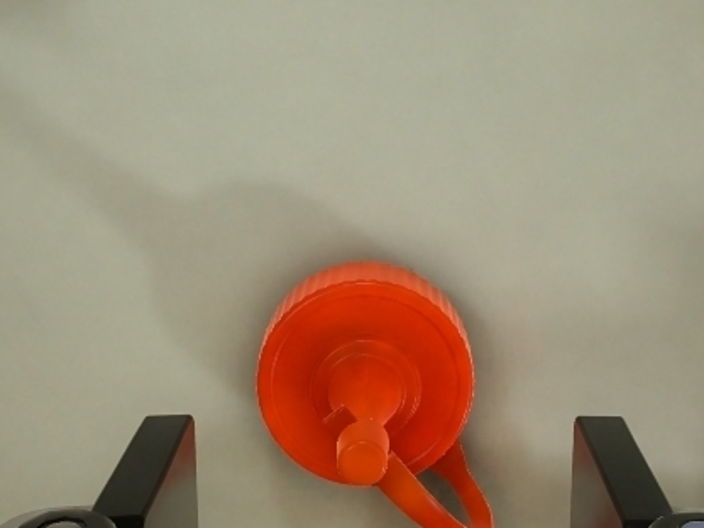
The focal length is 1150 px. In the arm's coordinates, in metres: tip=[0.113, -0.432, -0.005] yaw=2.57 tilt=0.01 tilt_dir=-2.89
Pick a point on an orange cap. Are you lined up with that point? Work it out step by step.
Orange cap: at (407, 388)
Where the gripper would land: (384, 453)
Gap right in the picture: about 0.005 m
Gap up in the picture: about 0.000 m
Picture right, in the arm's axes = (cos(yaw), sin(yaw)) = (cos(2.57), sin(2.57)) = (-0.841, 0.541)
Picture up, in the arm's axes = (-sin(yaw), cos(yaw)) = (-0.541, -0.841)
Move = gap right * picture right + gap up * picture up = 0.005 * (-0.841, 0.541) + 0.000 * (-0.541, -0.841) = (-0.004, 0.003) m
New position = tip + move = (0.113, -0.432) + (-0.004, 0.003) = (0.109, -0.429) m
Distance to move = sqrt((-0.004)^2 + 0.003^2) = 0.005 m
Lined up (within 0.02 m)? 0.005 < 0.02, so yes
